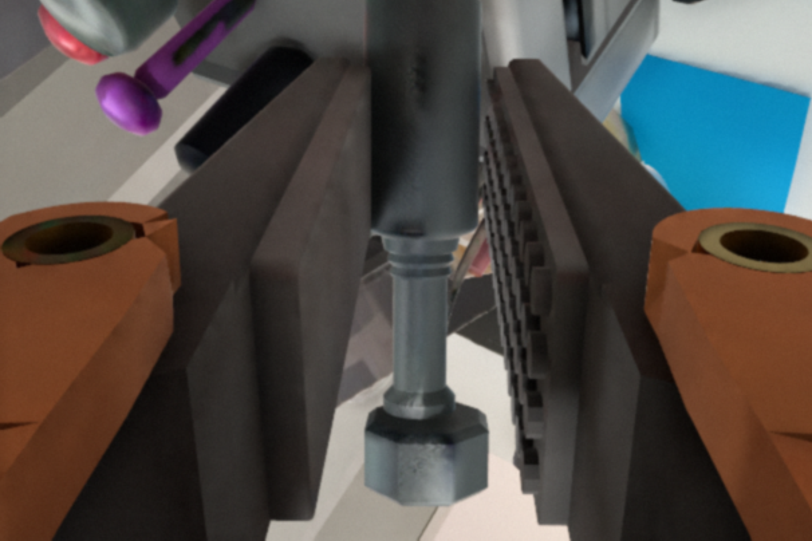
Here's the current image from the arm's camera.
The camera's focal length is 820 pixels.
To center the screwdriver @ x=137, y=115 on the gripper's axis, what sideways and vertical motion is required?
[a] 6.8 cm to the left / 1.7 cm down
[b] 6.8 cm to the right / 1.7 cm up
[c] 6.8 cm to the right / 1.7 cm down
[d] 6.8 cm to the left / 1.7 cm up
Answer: [a] 6.8 cm to the left / 1.7 cm down
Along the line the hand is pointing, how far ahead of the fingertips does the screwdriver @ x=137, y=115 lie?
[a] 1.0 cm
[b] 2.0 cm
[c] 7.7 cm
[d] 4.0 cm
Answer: [c] 7.7 cm
